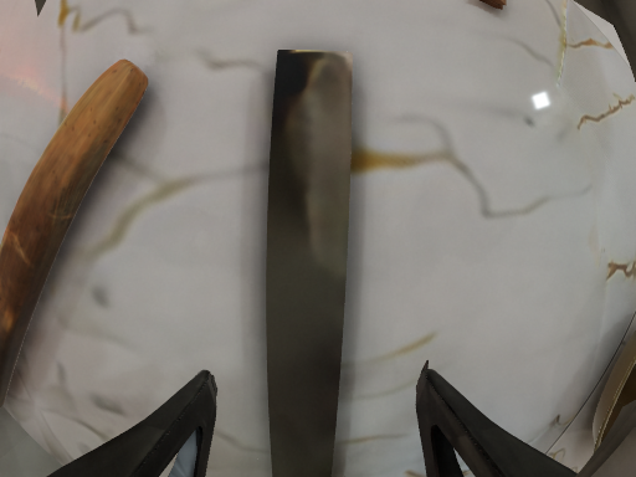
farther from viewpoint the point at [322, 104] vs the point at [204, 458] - The point at [322, 104]
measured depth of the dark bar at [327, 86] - 121 millimetres
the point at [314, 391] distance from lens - 132 millimetres
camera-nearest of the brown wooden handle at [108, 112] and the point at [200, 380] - The point at [200, 380]
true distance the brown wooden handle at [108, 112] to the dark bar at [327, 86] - 104 millimetres
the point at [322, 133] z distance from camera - 123 millimetres
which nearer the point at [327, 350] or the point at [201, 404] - The point at [201, 404]
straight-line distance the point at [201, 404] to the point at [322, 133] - 111 millimetres
